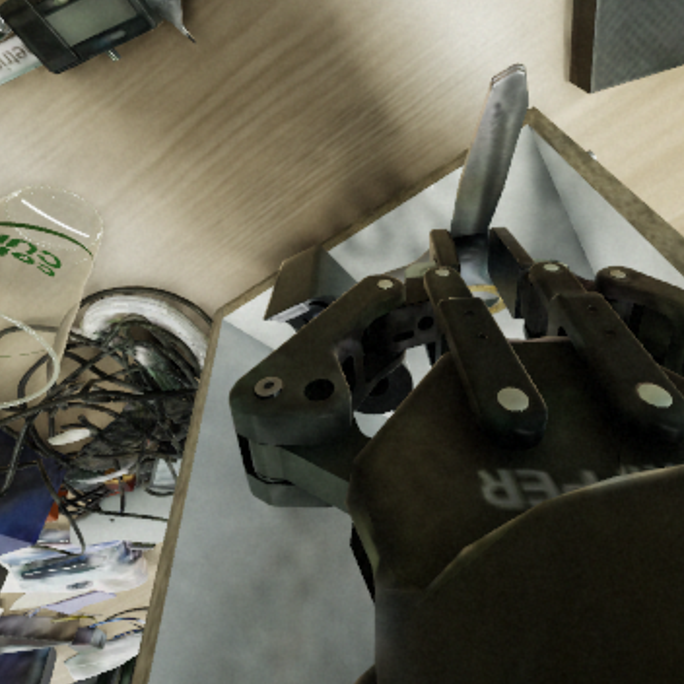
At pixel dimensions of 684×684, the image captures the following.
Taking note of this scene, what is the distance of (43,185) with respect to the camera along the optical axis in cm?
27.7

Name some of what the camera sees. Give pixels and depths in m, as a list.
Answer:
- tangled black cables (117, 445): 0.477 m
- digital caliper (84, 32): 0.190 m

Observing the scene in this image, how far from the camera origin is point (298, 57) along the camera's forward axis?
0.694 feet

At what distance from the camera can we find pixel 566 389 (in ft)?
0.271

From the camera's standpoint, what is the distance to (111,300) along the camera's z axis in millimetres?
357

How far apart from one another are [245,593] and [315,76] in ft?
1.028

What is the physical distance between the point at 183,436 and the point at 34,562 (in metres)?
0.383

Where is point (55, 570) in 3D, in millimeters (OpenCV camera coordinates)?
(-375, 277, 734)

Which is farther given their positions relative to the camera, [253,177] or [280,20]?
[253,177]

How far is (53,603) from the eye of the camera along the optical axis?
0.964m

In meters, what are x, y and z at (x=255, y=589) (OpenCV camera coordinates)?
(-0.045, 0.136, 0.309)

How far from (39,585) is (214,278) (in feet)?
2.195

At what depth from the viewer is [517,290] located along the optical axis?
131 mm

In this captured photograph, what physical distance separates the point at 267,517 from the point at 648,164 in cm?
40.1

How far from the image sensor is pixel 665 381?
0.073 m

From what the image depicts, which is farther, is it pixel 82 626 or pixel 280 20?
pixel 82 626

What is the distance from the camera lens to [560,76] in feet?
0.726
